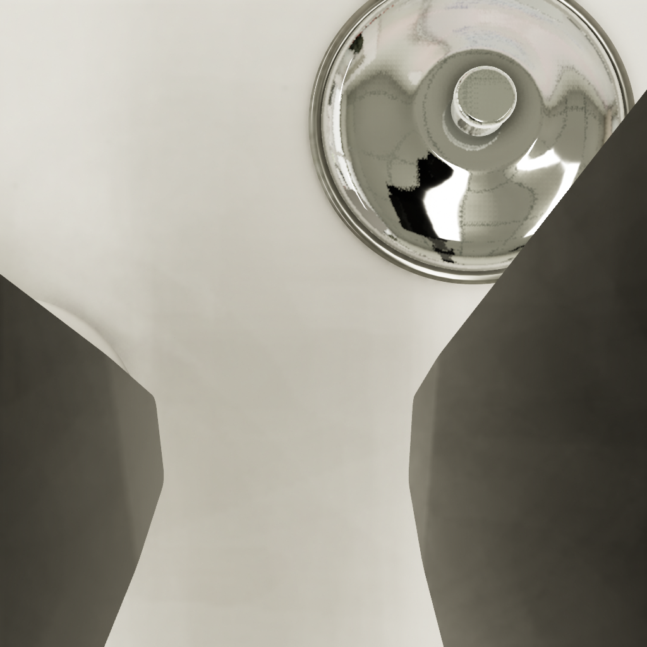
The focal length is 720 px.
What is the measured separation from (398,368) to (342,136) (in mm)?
68

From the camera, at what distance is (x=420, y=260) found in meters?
0.207

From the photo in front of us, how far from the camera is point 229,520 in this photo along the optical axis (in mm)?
205

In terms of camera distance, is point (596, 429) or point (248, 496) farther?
point (248, 496)

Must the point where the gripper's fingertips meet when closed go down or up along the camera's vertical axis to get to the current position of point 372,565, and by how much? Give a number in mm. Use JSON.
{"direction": "down", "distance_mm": 55}

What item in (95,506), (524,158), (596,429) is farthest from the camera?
(524,158)

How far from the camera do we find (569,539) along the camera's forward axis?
3.4 cm

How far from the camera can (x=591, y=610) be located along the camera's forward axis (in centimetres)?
3.2

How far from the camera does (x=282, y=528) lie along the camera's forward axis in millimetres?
204

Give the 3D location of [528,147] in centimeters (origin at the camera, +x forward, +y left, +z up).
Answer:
(20.0, -5.7, 4.9)

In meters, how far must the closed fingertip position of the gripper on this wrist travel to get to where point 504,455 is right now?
0.042

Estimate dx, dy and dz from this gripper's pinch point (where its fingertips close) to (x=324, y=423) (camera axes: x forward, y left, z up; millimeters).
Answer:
(123, -5, -16)

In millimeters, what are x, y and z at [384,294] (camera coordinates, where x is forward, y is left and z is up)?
(209, -18, 8)

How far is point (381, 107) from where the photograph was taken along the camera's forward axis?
0.668 feet

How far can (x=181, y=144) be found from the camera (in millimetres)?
213

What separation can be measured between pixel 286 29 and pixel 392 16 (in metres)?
0.032

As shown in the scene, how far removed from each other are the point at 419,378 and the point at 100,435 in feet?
0.501

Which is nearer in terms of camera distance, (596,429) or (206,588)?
(596,429)

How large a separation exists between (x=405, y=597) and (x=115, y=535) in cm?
15.4

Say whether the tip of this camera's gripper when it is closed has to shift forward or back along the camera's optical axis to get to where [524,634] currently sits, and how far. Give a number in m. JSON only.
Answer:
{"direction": "back", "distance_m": 0.041}

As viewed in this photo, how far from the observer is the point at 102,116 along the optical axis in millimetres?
214

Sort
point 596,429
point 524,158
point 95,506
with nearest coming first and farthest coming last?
point 596,429 < point 95,506 < point 524,158

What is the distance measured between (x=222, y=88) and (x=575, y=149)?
10.4 centimetres

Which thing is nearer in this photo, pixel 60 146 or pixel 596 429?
pixel 596 429

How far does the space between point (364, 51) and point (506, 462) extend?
0.184 m

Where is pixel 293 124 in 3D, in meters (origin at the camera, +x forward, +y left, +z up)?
(0.213, 0.009, 0.059)

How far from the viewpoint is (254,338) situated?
0.208m
